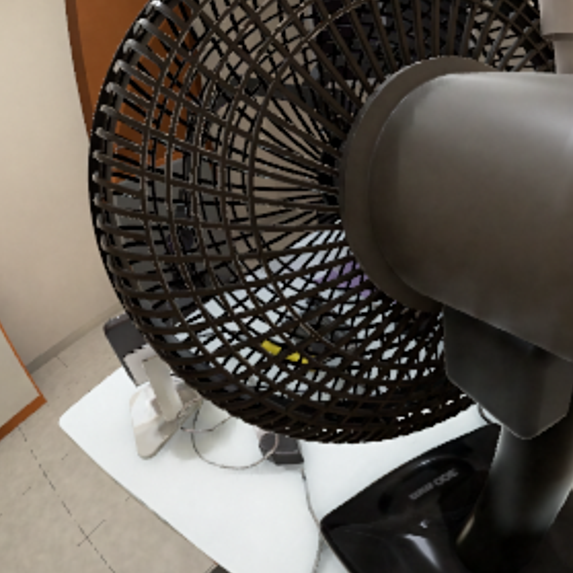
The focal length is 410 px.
(1) Check the photo: how much farther is the phone at (124, 335) than the black desk fan at (532, 216)?
a: 35.9 cm b: 60.6 cm c: 21.2 cm d: 102.4 cm
Solution: a
(2) Next: depth of the point at (183, 498) minus depth of the point at (187, 362).
a: 50.3 cm b: 106.5 cm c: 11.2 cm d: 23.7 cm
Solution: d
(3) So how far away from us is the point at (136, 356) in this picture?
a: 49.1 cm b: 93.2 cm
Solution: a
(4) Give me the depth of the point at (140, 557).
a: 217.3 cm b: 306.7 cm c: 109.1 cm d: 154.0 cm
Solution: c
(5) Looking at this photo, would you say the point at (313, 362) is nearer to the camera than the point at (17, 477)?
a: No b: Yes
Solution: b
(6) Estimate how far the phone at (124, 335) lies from the black desk fan at (532, 216) in the physical scene.
a: 44.2 cm b: 84.9 cm c: 163.0 cm
Solution: a
(7) Is the point at (512, 284) less than 5 cm away from where the picture was taken?
a: Yes b: No
Solution: b
